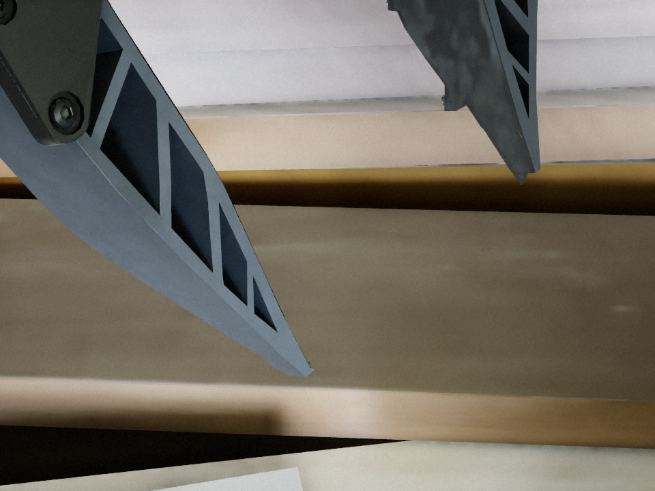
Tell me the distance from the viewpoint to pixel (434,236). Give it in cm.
48 cm
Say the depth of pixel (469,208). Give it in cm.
50 cm
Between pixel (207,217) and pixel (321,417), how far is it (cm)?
16 cm
